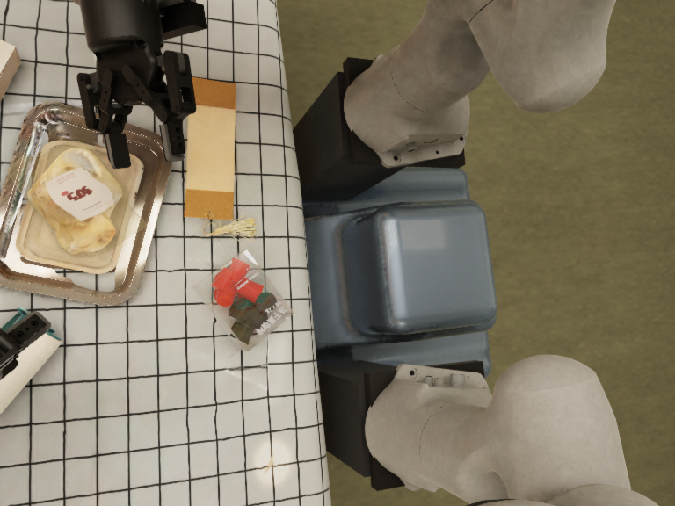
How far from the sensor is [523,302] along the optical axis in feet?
5.987

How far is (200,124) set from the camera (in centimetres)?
78.5

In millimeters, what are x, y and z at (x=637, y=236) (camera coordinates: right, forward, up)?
(1141, 2038, 62)

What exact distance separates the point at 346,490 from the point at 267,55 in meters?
1.224

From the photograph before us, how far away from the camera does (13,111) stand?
706mm

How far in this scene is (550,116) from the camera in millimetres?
1964

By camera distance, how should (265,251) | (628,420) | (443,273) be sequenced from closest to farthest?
(265,251)
(443,273)
(628,420)

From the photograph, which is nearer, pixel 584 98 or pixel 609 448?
pixel 609 448

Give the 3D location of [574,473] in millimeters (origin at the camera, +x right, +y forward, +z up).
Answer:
(204, 462, -190)

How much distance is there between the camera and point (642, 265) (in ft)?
6.654

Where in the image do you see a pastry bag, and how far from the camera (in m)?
[73,188], 0.664 m

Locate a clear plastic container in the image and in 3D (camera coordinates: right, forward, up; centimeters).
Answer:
(259, 305), at (-10.3, 70.8, -6.9)

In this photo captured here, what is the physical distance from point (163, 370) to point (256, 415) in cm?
14.4

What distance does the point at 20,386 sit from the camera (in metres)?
0.641

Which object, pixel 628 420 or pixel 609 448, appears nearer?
pixel 609 448

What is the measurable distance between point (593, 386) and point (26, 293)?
0.662 metres

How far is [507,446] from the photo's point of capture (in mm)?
499

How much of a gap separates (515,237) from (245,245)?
1.297m

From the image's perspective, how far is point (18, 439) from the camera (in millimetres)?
663

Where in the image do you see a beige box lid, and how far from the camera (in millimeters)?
[40,238], 690 millimeters
